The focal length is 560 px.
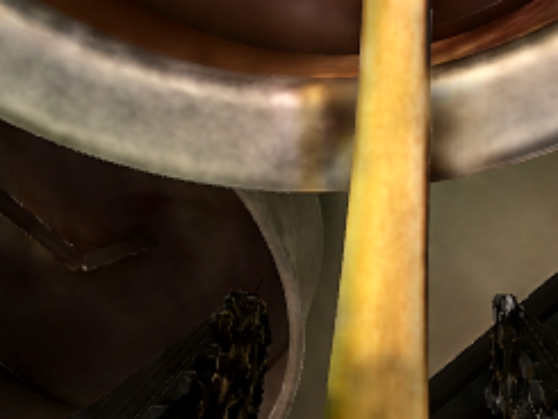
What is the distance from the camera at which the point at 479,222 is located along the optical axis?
257 mm

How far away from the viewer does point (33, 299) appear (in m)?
0.28

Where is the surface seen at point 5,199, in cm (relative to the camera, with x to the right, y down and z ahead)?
(-8.5, -0.5, 21.0)

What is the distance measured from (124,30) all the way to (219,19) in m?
0.03

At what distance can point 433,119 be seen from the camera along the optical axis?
0.365 ft

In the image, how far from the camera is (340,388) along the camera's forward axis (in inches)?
3.83

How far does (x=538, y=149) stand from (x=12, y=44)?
109mm

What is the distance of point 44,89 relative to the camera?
0.417 ft

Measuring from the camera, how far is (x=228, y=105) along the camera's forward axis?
12.2cm

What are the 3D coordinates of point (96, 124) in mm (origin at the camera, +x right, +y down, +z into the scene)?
(-35, -19, 126)

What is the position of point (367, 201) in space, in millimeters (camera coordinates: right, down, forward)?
(18, -2, 104)

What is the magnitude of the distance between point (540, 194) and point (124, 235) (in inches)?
7.36

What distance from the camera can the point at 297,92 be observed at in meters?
0.12

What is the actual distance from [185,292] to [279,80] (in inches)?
6.36

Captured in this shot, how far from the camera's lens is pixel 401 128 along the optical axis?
106 millimetres

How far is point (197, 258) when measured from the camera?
0.26 metres
